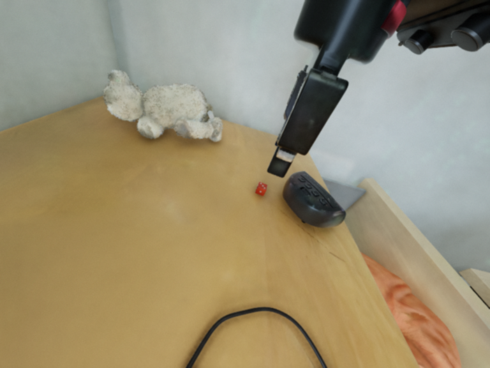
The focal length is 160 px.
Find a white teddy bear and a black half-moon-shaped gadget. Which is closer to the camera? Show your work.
White teddy bear: at (177, 105), depth ~ 26.8 cm
Black half-moon-shaped gadget: at (314, 203), depth ~ 21.7 cm
Compare the depths: 21.7 < 26.8
Closer: black half-moon-shaped gadget
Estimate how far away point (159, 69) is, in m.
0.417
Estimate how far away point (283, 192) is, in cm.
25.7
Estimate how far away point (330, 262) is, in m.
0.202
